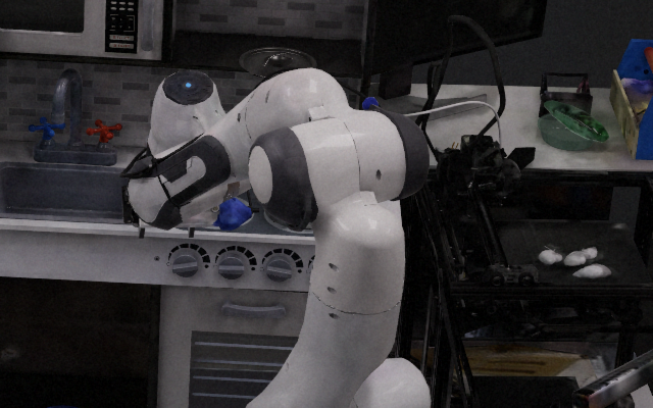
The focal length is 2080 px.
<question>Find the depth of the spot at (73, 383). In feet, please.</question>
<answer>Its depth is about 11.7 ft.</answer>
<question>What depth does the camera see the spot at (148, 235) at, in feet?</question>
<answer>About 10.3 ft from the camera.</answer>
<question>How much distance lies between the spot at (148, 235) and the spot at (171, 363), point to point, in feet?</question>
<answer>Estimated: 0.8 ft.</answer>
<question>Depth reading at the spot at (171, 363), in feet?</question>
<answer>About 10.7 ft from the camera.</answer>
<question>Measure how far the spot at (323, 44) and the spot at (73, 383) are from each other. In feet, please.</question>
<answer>About 2.5 ft apart.</answer>
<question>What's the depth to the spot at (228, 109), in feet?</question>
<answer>Roughly 11.0 ft.</answer>
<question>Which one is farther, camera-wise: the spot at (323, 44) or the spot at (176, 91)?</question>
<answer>The spot at (323, 44) sits farther back.</answer>
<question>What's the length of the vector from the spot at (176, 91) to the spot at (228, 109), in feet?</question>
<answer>Best guess: 1.9 ft.</answer>
